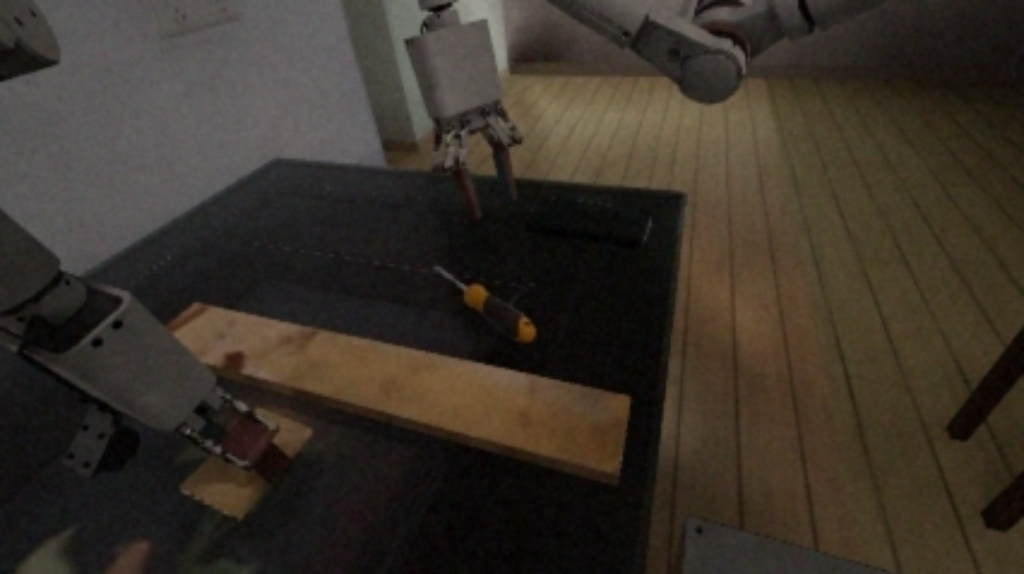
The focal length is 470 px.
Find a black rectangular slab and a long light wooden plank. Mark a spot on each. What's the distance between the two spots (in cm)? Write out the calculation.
Black rectangular slab: at (602, 219), depth ~ 69.2 cm
Long light wooden plank: at (462, 409), depth ~ 44.6 cm
Difference across the image ~ 26.7 cm
Depth difference = 69.2 - 44.6 = 24.6 cm
Straight-line distance = sqrt(difference across the image**2 + depth difference**2) = sqrt(26.7**2 + 24.6**2) = 36.3 cm
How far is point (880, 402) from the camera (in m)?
1.358
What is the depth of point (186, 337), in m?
0.561
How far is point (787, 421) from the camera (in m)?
1.334
